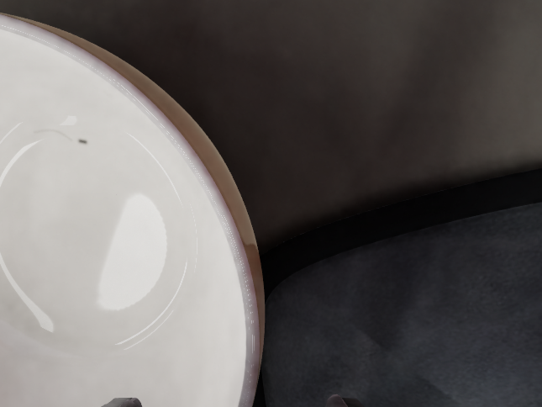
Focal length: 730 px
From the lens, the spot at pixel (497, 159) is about 7.2 inches away.
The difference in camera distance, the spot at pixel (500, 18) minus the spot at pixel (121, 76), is 1.9 inches.
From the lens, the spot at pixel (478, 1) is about 6.8 inches away.
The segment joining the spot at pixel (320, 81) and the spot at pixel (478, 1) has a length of 1.7 inches.
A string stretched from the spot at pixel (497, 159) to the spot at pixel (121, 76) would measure 4.0 inches.
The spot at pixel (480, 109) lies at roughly 7.1 inches from the camera.
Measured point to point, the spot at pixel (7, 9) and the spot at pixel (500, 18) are 5.0 inches apart.
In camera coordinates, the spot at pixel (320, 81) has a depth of 7.3 inches.
